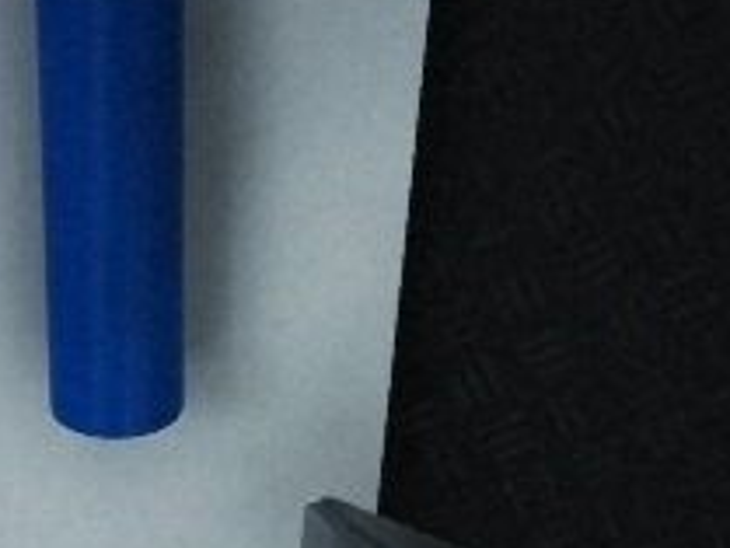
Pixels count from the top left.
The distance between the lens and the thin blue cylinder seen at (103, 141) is 13 cm.
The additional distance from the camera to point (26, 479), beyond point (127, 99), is 3 cm.
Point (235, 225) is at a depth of 15 cm.
